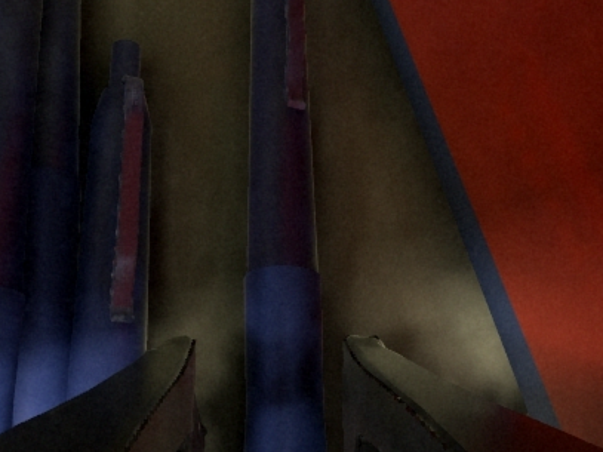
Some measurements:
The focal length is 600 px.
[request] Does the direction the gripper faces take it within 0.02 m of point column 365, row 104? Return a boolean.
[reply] false
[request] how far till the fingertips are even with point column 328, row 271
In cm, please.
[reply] 2.0
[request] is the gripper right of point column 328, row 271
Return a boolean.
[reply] false
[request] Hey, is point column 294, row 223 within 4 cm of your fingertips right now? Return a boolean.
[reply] true
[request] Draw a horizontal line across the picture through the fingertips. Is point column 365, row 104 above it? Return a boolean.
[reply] true
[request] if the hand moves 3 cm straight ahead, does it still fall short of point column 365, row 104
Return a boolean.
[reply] true
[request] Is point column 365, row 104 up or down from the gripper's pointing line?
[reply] up
